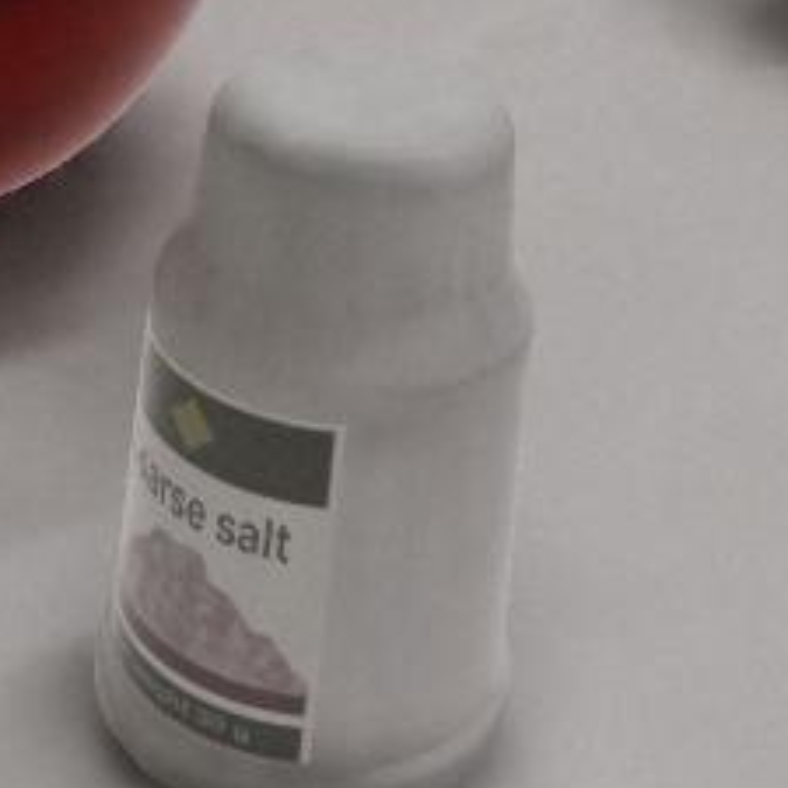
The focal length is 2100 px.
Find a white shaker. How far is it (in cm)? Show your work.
Location: (404, 351)
Edges: (137, 412), (521, 460)
Size in pixels = √((521 − 137)² + (460 − 412)²) = 387 px
Actual size ≈ 3.8 cm
Distance from the camera = focal length × actual size / size in pixels = 2100 × 3.8 / 387 = 20.6 cm
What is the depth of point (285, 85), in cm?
19.8
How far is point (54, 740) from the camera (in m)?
0.223
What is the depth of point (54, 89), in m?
0.285
